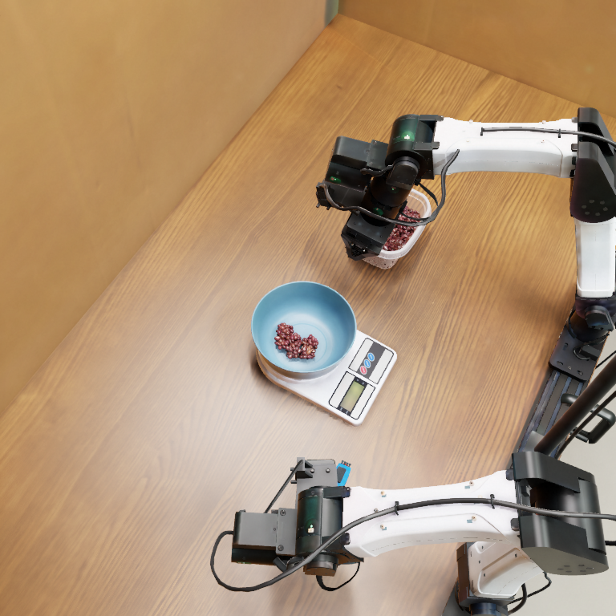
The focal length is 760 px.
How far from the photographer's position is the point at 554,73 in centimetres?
160.8

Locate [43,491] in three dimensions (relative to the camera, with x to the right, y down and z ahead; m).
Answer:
(-0.403, 0.280, 1.161)

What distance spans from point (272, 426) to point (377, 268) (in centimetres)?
36.4

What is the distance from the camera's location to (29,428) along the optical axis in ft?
3.981

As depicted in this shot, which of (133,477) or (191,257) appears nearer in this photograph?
(133,477)

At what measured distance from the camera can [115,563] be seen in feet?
3.640

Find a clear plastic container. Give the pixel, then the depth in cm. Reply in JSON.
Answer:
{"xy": [386, 260], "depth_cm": 135.9}

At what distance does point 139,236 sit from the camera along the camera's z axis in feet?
4.535

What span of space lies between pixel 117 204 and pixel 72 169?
16.2cm

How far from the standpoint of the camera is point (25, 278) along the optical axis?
1121mm

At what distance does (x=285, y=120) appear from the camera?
1583mm

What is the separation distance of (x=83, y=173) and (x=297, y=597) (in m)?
0.695

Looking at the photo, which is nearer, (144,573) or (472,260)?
(144,573)

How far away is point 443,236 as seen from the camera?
1.440 meters

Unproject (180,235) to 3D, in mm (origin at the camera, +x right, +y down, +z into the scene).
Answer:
(-239, -136, 1421)

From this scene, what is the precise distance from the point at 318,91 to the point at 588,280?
29.60 inches

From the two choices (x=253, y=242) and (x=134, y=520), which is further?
(x=253, y=242)

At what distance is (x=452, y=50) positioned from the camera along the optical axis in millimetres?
1689
